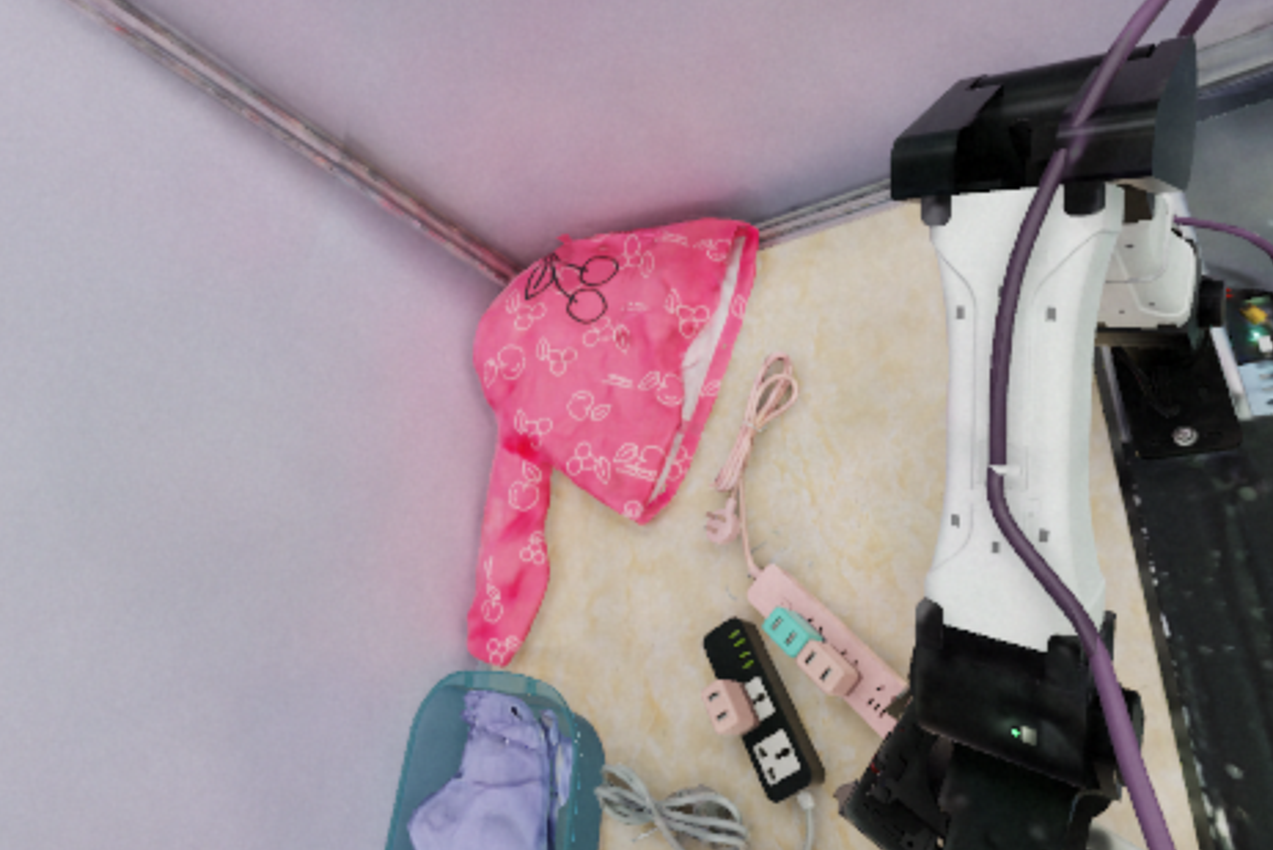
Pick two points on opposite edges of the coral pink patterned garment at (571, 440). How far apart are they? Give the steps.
True span ≈ 58.4 cm
Endpoints: (496, 665), (642, 228)
Span in pixels = √((642 - 496)² + (665 - 228)²) = 461 px
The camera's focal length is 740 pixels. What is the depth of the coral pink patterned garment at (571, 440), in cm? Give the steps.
Depth = focal length × true span / span in pixels = 740 × 58.4 / 461 = 93.7 cm
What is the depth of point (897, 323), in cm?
78.5
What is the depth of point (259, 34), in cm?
77.0
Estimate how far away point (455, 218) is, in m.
1.040
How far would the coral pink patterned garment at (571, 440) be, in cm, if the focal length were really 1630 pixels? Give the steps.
Depth = focal length × true span / span in pixels = 1630 × 58.4 / 461 = 206.5 cm
